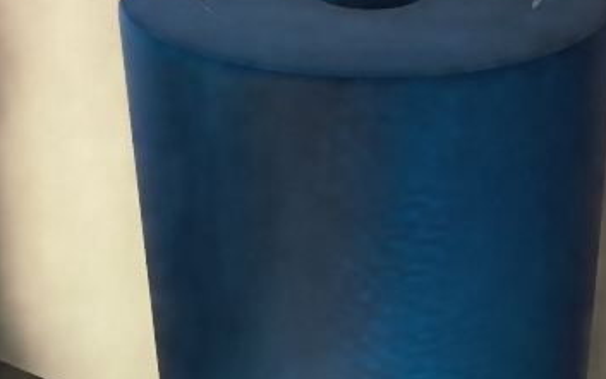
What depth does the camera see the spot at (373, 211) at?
75 mm
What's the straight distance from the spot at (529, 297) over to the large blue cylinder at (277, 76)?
22 mm
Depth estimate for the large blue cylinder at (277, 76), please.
72 mm
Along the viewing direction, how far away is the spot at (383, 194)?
74 mm
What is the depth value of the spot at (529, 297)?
81 mm
